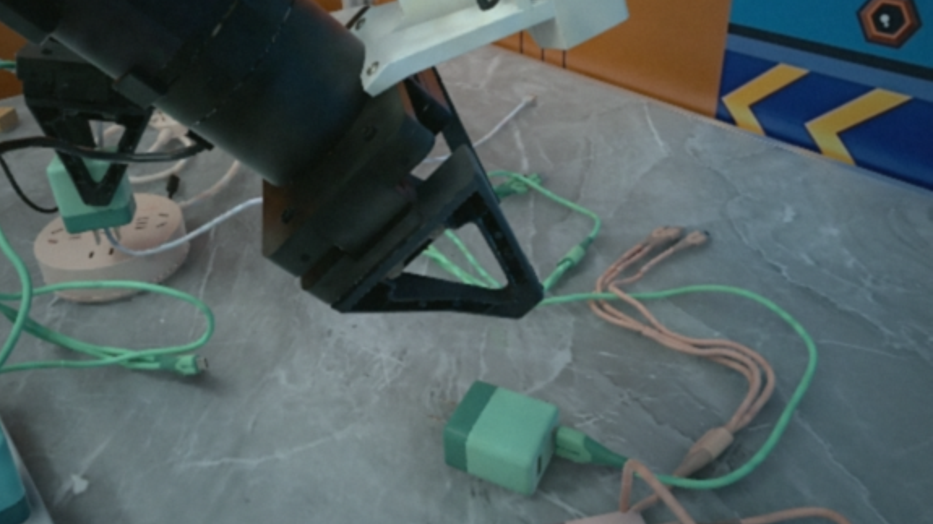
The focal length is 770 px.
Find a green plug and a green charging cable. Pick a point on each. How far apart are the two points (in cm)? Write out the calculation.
Green plug: at (492, 446), depth ~ 35.1 cm
Green charging cable: at (800, 331), depth ~ 40.5 cm
Gap across the image ~ 17.4 cm
Depth gap = 40.5 - 35.1 = 5.4 cm
Total distance = sqrt(gap across the image**2 + depth gap**2) = sqrt(17.4**2 + 5.4**2) = 18.2 cm
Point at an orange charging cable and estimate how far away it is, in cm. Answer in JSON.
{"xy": [692, 459], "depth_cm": 35.6}
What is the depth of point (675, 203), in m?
0.577
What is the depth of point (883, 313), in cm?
45.2
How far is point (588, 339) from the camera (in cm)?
44.9
